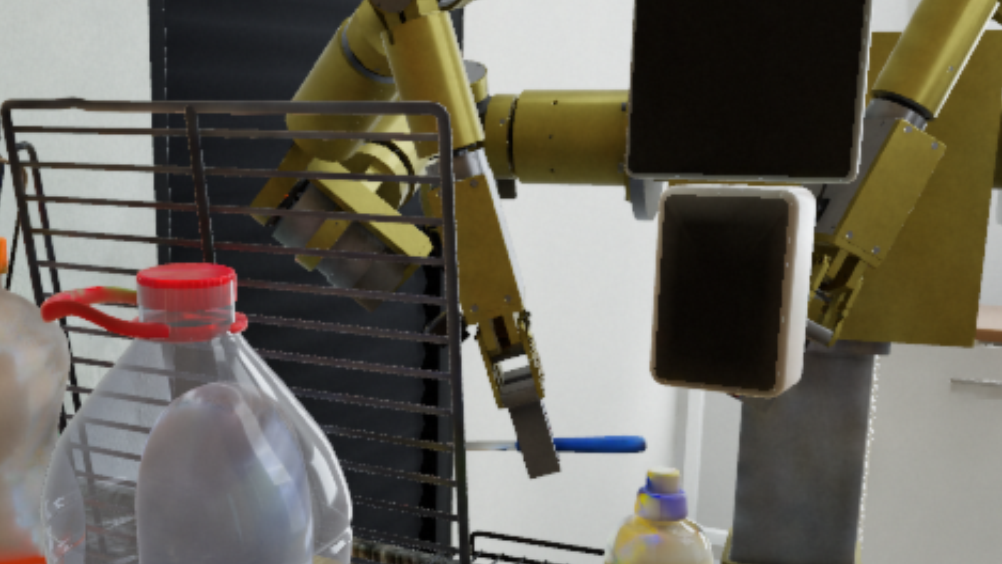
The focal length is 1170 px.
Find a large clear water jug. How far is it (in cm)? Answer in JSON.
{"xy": [152, 541], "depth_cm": 56.0}
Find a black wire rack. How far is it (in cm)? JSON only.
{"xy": [212, 105], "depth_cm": 60.9}
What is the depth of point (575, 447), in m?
0.829
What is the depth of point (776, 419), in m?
1.203
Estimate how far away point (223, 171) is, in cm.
62.3
